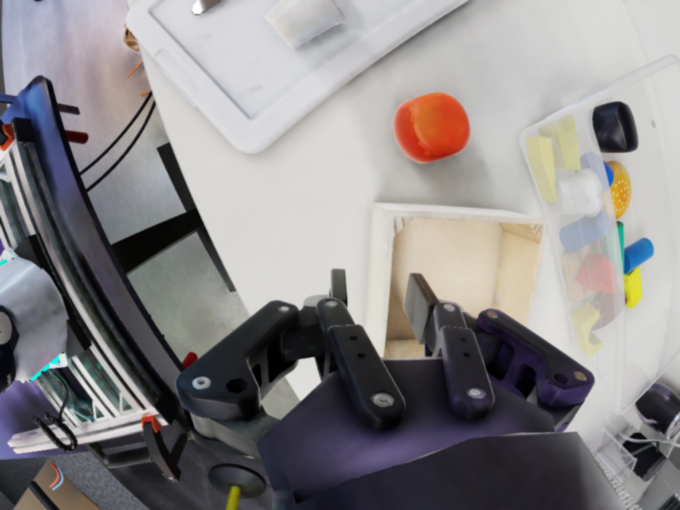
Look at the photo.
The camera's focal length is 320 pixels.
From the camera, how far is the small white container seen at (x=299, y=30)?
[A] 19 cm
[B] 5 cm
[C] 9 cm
[A] 19 cm
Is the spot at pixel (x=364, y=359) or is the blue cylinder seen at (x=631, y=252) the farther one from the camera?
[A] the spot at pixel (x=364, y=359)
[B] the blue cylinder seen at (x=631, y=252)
[B] the blue cylinder seen at (x=631, y=252)
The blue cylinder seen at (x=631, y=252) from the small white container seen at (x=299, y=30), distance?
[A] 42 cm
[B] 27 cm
[A] 42 cm
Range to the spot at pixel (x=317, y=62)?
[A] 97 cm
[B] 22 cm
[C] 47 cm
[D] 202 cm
[B] 22 cm
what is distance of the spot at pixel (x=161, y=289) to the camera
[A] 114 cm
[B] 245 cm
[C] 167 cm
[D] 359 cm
[A] 114 cm
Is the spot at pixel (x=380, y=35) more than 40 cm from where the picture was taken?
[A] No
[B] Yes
[A] No
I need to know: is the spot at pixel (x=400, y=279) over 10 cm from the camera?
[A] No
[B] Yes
[B] Yes
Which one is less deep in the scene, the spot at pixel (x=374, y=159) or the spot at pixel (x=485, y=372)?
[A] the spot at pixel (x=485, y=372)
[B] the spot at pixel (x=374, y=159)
[A] the spot at pixel (x=485, y=372)
